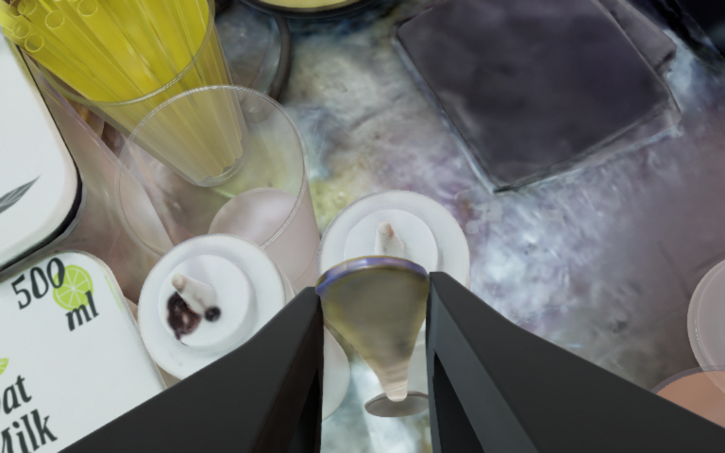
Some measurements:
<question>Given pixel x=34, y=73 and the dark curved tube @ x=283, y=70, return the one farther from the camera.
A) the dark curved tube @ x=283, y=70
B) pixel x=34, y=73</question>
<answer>A</answer>
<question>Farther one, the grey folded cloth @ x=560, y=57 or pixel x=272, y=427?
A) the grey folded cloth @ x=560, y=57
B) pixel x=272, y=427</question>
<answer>A</answer>
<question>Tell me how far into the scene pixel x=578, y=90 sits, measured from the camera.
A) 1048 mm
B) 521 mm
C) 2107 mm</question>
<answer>B</answer>
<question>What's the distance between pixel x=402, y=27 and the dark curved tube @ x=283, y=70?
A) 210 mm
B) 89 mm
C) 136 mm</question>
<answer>B</answer>
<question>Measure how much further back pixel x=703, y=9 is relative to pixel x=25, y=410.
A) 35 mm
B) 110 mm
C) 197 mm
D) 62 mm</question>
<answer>C</answer>
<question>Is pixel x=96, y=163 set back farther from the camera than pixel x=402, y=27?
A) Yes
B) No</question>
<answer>B</answer>
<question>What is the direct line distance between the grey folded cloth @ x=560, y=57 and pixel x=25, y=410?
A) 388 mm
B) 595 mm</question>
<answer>A</answer>
